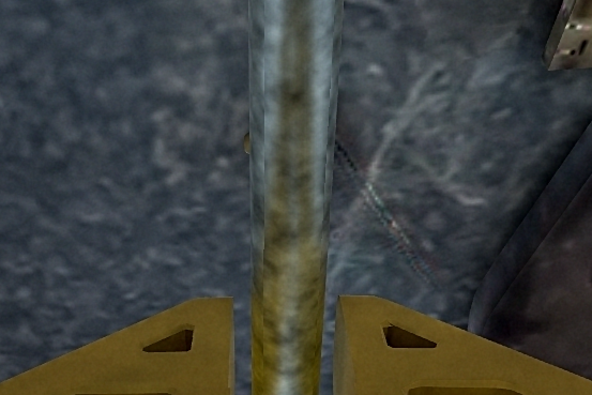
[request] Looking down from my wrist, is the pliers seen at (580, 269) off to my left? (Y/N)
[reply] N
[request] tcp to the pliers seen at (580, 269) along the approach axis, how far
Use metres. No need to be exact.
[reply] about 0.05 m
